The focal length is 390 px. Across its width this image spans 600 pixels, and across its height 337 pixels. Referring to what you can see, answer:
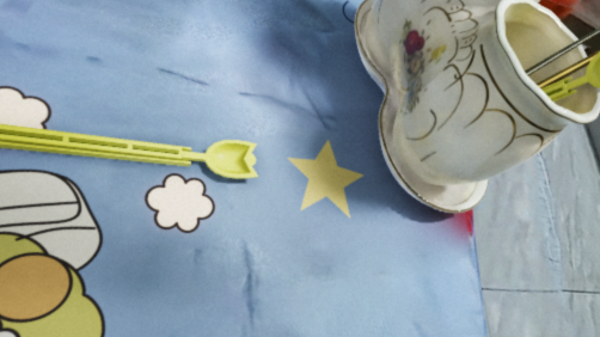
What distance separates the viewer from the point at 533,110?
189mm

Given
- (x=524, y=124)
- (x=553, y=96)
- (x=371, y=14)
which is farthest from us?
(x=371, y=14)

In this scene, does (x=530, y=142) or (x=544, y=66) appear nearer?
(x=530, y=142)

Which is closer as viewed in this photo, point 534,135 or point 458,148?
point 534,135

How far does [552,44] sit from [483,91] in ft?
0.238

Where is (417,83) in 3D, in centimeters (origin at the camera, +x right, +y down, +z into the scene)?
(7.6, -5.5, 24.4)

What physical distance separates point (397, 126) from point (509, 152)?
0.265 feet

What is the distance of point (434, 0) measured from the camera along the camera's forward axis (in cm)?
23.6

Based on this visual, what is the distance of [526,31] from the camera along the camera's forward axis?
0.745 ft

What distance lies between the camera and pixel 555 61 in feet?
0.745

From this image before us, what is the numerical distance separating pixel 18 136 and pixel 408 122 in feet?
0.664

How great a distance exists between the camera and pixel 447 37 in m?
0.229

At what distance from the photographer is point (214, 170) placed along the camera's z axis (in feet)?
0.744

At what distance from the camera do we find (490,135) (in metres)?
0.205

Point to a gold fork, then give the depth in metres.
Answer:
[564, 72], 0.219 metres

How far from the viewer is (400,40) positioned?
0.876 feet

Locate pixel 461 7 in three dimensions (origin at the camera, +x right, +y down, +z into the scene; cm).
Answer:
(9.8, -9.7, 22.8)

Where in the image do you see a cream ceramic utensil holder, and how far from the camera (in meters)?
(466, 106), 0.207 meters
